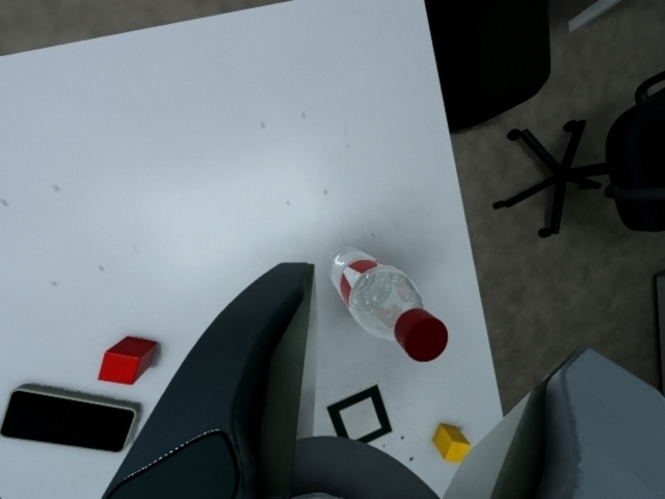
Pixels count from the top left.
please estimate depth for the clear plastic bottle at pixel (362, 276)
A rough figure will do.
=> ~20 centimeters.
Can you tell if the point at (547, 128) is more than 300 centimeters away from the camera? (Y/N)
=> N.
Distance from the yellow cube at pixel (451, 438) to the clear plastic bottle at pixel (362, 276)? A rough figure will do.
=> ~42 centimeters.
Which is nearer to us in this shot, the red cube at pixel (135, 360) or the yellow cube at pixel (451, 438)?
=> The red cube.
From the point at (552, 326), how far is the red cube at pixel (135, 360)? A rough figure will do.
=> ~207 centimeters.
